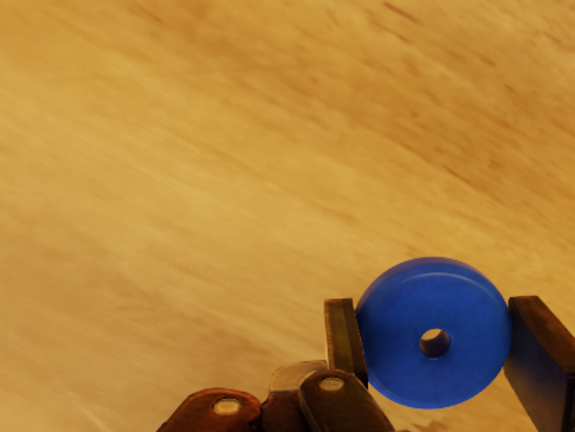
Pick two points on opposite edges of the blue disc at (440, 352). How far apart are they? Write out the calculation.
Real size ~ 3.8 cm
Edges: (421, 257), (451, 406)
Size in the image = sqrt((451 - 421)**2 + (406 - 257)**2) = 152 px
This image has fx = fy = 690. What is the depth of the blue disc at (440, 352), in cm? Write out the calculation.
Depth = focal length * real size / size in the image = 690 * 3.8 / 152 = 17.2 cm
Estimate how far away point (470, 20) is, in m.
0.21
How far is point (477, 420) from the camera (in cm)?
25.2
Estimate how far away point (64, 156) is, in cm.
21.1
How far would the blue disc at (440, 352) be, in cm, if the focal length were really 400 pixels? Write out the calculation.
Depth = focal length * real size / size in the image = 400 * 3.8 / 152 = 10.0 cm
